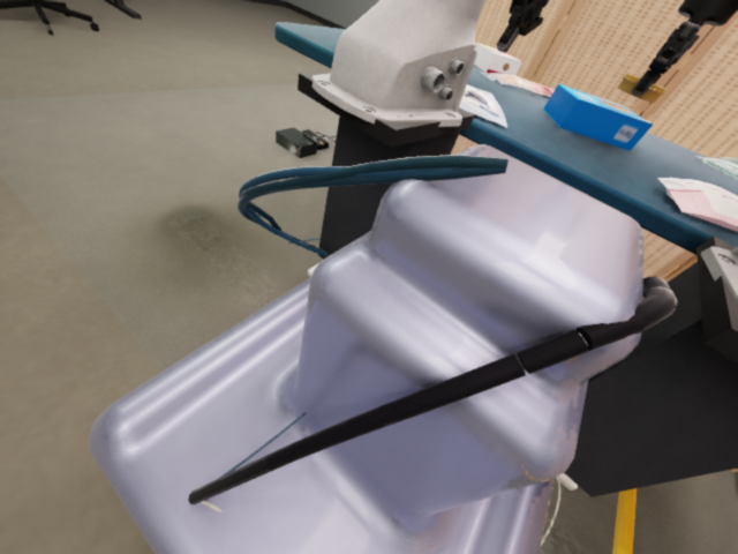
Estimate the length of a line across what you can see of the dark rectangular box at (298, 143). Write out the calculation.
Actual size ~ 25.0 cm
Edge pixels: (278, 130), (314, 154)
Apparent size = sqrt((314 - 278)**2 + (154 - 130)**2) = 43 px
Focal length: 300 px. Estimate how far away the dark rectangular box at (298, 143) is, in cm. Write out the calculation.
Depth = focal length * actual size / apparent size = 300 * 25.0 / 43 = 174.4 cm
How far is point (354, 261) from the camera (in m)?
0.262
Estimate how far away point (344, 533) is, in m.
0.374
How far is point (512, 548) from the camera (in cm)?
38.8
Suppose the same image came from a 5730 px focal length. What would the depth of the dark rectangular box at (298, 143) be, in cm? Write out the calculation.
Depth = focal length * actual size / apparent size = 5730 * 25.0 / 43 = 3331.4 cm
